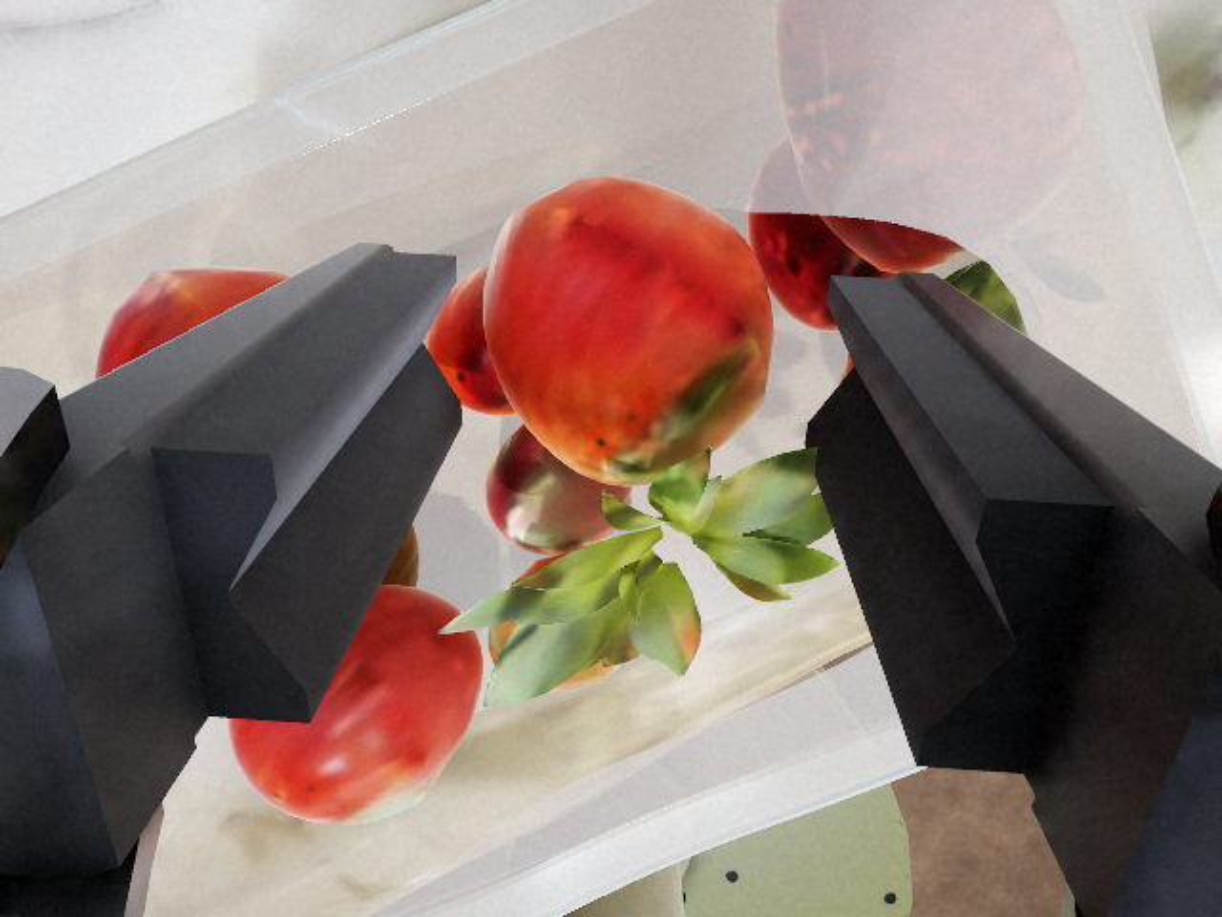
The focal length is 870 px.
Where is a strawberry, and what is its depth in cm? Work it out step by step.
Position in the image: (621, 371)
Edge pixels: (569, 183), (648, 657)
Span in the image = sqrt((648 - 569)**2 + (657 - 183)**2) = 481 px
True span ~ 5.9 cm
Distance = focal length * true span / span in the image = 870 * 5.9 / 481 = 10.7 cm
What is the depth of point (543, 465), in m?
0.124
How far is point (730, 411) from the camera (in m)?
0.105
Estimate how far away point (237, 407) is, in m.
0.059
